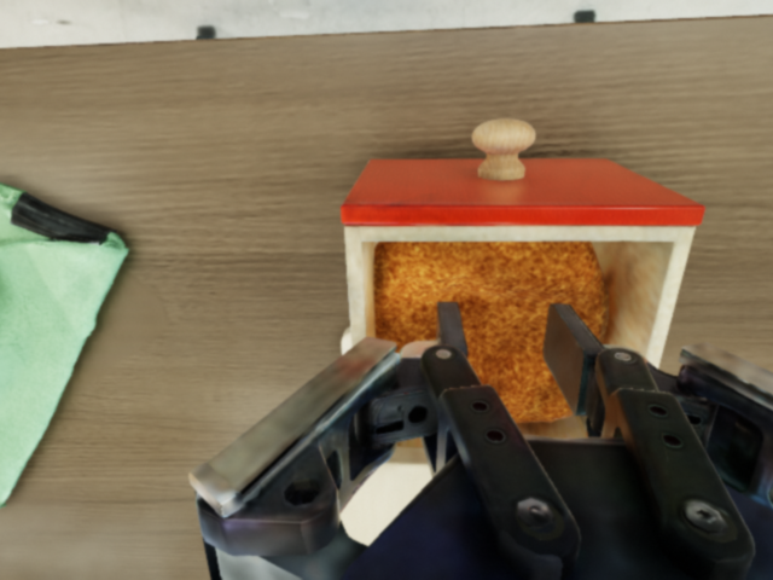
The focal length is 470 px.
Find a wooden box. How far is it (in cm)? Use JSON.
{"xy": [611, 206], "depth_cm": 14.5}
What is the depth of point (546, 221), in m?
0.148
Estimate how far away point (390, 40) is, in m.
0.215
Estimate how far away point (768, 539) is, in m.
0.073
